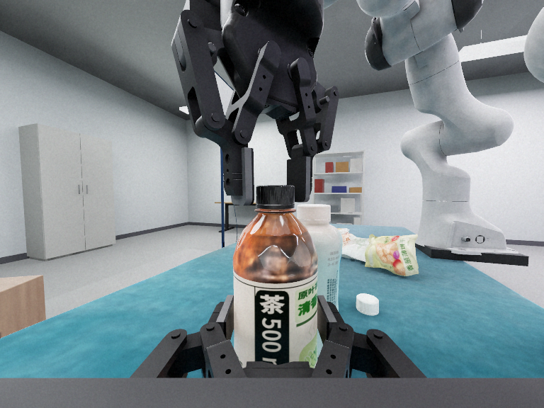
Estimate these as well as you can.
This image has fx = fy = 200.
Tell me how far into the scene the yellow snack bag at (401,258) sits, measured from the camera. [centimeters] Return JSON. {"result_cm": 43.5}
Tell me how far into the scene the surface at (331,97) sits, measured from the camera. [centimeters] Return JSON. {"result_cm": 17.5}
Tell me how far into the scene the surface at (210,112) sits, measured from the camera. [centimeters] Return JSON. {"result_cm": 11.2}
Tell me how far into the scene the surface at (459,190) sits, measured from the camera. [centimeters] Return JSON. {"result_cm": 55.9}
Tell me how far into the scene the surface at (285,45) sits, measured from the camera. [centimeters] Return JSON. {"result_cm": 14.3}
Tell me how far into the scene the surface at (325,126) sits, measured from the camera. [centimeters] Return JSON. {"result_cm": 17.2}
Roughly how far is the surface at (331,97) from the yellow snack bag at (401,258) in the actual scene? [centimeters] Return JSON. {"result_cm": 40.8}
